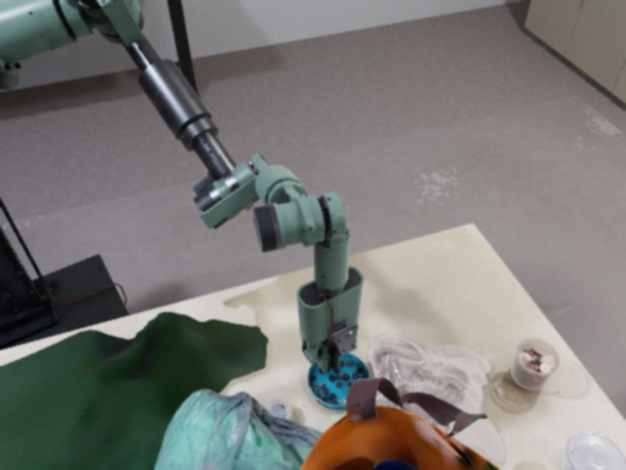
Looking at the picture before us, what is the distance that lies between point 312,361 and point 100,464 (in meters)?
0.347

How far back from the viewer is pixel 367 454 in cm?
62.0

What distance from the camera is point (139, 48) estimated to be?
3.287 ft

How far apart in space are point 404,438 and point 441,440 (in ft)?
0.150

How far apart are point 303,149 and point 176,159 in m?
0.606

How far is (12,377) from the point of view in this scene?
951 millimetres

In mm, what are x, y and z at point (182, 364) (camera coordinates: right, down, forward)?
(-219, 217, 967)

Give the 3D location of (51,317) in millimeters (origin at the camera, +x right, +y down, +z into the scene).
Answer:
(-738, 233, 1623)

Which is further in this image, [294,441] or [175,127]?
[175,127]

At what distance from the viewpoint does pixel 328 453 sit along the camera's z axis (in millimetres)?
590

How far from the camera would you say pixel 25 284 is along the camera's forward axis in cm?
152.6

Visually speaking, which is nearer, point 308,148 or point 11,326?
point 11,326

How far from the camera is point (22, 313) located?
158.3 cm

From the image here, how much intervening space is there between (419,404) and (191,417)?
306 mm

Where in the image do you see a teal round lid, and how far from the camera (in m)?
(330,386), 0.947 m

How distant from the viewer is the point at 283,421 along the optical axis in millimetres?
802

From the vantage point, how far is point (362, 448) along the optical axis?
2.004 feet

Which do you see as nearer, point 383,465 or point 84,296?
point 383,465
